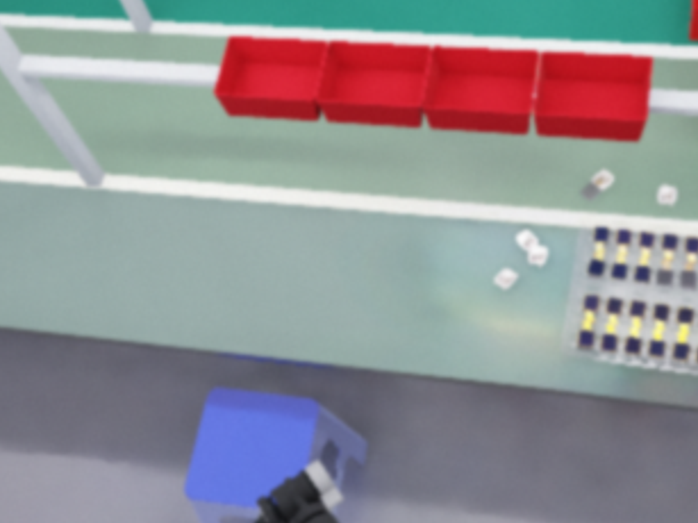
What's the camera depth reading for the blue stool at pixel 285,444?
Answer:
Approx. 251 cm.
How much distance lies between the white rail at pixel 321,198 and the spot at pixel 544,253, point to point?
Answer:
Approx. 55 cm.
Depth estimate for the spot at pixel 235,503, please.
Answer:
Approx. 246 cm.
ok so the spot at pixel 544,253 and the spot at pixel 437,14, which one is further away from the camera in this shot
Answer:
The spot at pixel 437,14.
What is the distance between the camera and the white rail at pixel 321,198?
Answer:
Approx. 249 cm.
